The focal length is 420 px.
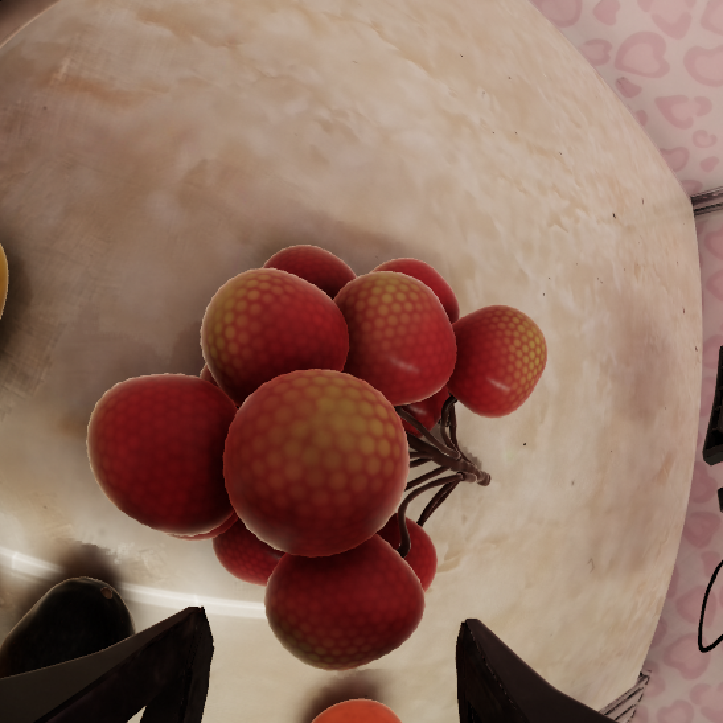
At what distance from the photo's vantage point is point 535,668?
0.240 m

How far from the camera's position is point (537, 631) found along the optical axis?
9.41 inches

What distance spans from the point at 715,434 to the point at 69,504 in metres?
0.317

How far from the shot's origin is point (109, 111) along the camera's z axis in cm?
12.8

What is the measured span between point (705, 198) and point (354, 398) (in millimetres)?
733

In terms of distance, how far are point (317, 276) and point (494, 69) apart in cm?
24.5

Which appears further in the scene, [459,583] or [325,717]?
[459,583]

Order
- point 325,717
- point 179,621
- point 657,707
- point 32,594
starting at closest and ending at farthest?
1. point 179,621
2. point 32,594
3. point 325,717
4. point 657,707

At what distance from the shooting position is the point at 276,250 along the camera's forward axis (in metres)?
0.164

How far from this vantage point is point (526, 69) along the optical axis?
0.270 meters

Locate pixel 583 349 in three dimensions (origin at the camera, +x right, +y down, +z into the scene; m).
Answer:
(0.155, -0.007, 0.270)

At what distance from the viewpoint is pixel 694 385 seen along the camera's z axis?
0.413 meters

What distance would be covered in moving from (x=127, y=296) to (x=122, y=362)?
0.023 m

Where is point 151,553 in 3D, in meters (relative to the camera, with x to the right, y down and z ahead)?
(-0.077, 0.071, 0.132)

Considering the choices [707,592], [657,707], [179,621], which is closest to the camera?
[179,621]

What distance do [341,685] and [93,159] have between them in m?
0.253

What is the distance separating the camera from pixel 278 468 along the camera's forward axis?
0.066 m

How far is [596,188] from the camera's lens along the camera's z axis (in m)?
0.303

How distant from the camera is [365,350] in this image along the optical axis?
0.109 m

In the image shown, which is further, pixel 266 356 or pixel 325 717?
pixel 325 717

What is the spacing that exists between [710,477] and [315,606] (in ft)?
2.016

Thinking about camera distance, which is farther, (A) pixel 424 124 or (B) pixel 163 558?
(A) pixel 424 124

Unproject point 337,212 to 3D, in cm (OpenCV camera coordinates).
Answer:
(-1.1, -6.5, 17.8)
